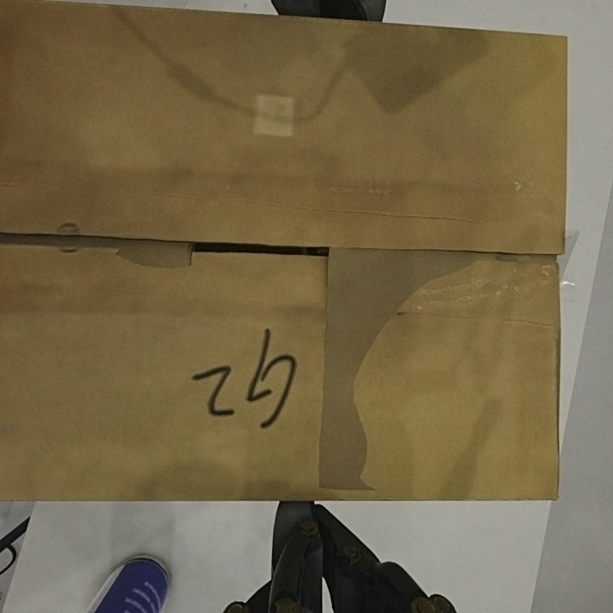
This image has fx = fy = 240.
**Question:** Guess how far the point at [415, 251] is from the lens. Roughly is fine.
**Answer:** 12 cm

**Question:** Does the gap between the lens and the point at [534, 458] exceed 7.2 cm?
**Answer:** Yep

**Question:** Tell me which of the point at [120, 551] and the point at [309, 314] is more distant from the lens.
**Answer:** The point at [120, 551]

